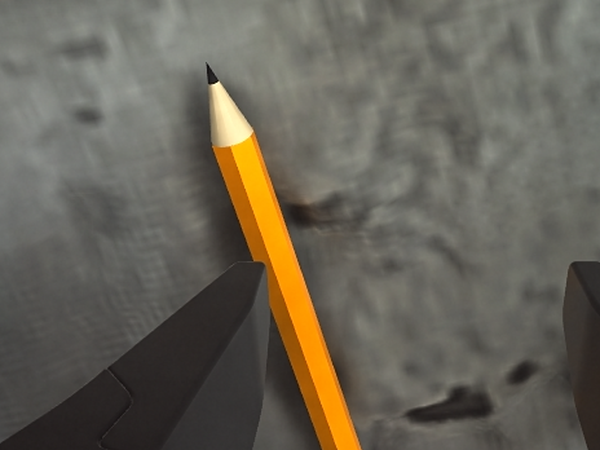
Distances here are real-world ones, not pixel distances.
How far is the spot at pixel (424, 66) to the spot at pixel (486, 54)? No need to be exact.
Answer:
1 centimetre
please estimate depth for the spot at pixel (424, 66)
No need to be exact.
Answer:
19 centimetres
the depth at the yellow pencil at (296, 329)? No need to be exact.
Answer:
22 centimetres
